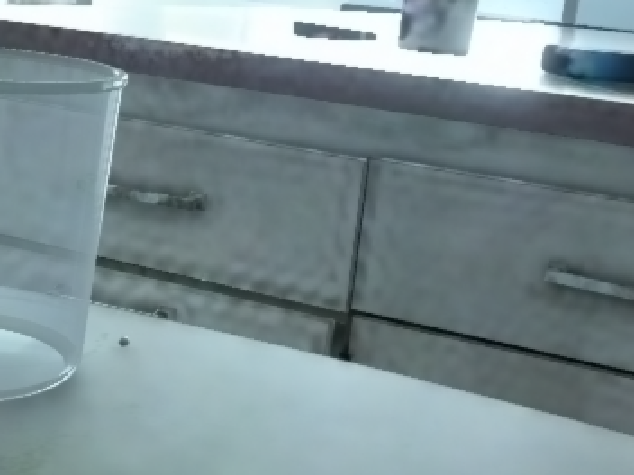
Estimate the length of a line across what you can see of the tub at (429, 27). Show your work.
True size ≈ 8.7 cm
Edge pixels: (401, 2), (477, 10)
Size in pixels = √((477 - 401)² + (10 - 2)²) = 76 px
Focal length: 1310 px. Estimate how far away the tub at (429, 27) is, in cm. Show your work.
Distance = focal length · true size / size in pixels = 1310 · 8.7 / 76 = 150.0 cm
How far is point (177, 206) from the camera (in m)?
1.375
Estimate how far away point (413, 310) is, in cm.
130.5
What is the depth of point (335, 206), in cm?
132.6
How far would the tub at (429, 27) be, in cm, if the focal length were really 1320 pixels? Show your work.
Distance = focal length · true size / size in pixels = 1320 · 8.7 / 76 = 151.1 cm
